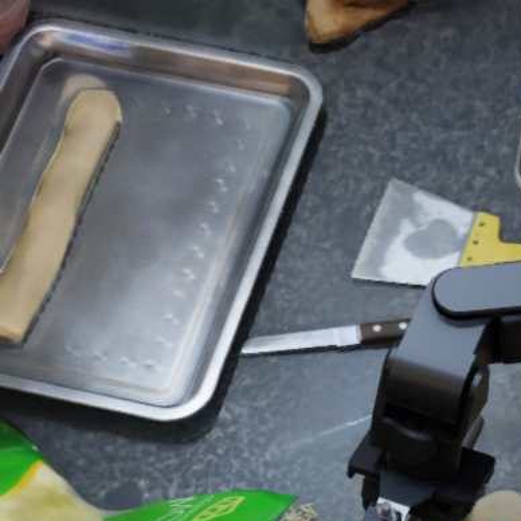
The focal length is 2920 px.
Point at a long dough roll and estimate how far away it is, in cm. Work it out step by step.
Location: (38, 258)
Endpoints: (30, 204), (75, 223)
Size in pixels = √((75 − 30)² + (223 − 204)²) = 49 px
Real size ≈ 4.3 cm
Depth = focal length × real size ÷ size in pixels = 2920 × 4.3 ÷ 49 = 256.2 cm
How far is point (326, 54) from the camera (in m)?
2.676
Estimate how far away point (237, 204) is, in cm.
257.3
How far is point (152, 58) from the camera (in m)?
2.649
